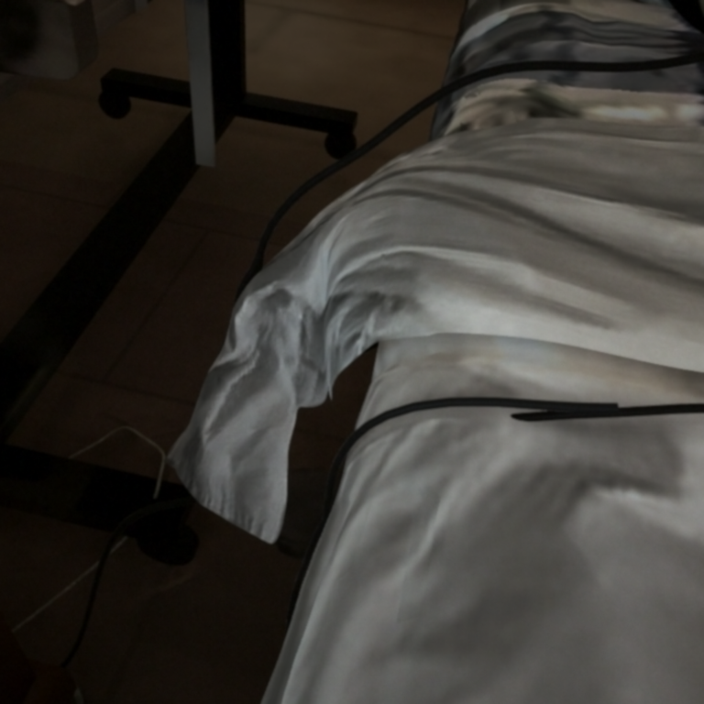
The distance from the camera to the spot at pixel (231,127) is 175 centimeters.
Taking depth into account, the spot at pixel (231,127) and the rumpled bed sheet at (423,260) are 155 centimeters apart.
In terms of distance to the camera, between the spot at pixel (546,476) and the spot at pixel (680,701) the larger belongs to the spot at pixel (546,476).
